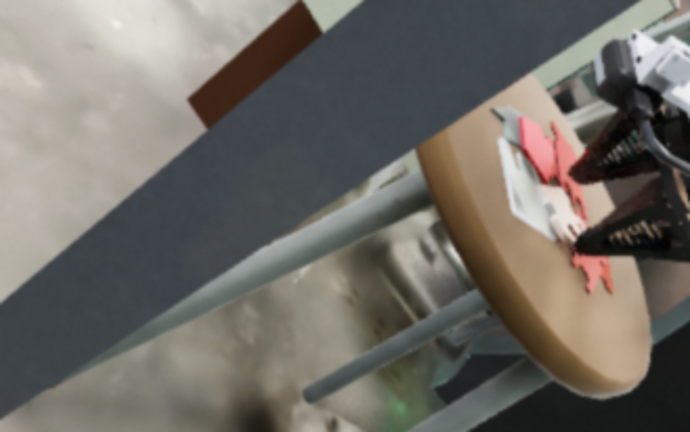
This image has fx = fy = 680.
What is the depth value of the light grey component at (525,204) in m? 0.455
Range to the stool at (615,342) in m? 0.477
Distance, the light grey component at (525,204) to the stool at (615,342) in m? 0.131
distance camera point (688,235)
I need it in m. 0.402
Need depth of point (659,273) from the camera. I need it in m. 1.727
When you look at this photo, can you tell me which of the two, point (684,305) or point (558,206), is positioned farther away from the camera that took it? point (684,305)
